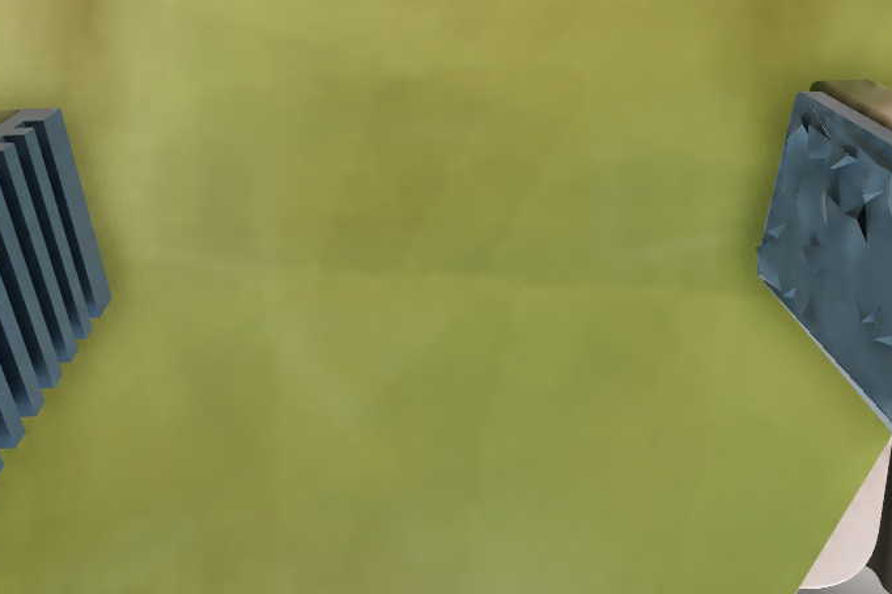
Operator: In the picture from the camera on the wrist, what's the up/down difference between the spot at pixel <281, 114> and the gripper's direction line (cm)?
Robot: 0.4 up
Operator: The spot at pixel <281, 114> — how far ahead of the fingertips along the approach axis (cm)? Leave out the unit.
Robot: 1.7
Operator: How far must the end effector travel sideways and vertically to aim directly at the spot at pixel <398, 237> (cm)?
Robot: 0.3 to the left, 1.2 down
Operator: how far in front of the tool tip is the spot at pixel <398, 237>, along the approach
(in cm) Leave out the unit.
Robot: 1.2
Operator: In which lateral direction, left or right, does the spot at pixel <281, 114> sit relative to the gripper?
Robot: left
